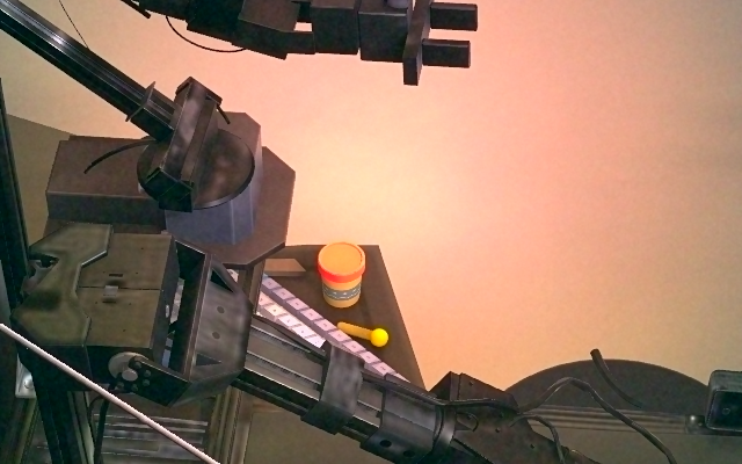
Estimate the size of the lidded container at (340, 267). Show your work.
True size ~ 6.4 cm
Edge pixels: (341, 241), (341, 307)
Size in pixels = 307 - 241 = 66 px
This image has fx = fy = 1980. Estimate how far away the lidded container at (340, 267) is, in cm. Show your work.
Distance = focal length * true size / size in pixels = 1980 * 6.4 / 66 = 192.0 cm
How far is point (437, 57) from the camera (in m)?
1.554
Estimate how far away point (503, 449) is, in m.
1.219
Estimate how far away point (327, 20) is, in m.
1.557
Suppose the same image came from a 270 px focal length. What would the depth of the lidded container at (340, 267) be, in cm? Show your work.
Distance = focal length * true size / size in pixels = 270 * 6.4 / 66 = 26.2 cm
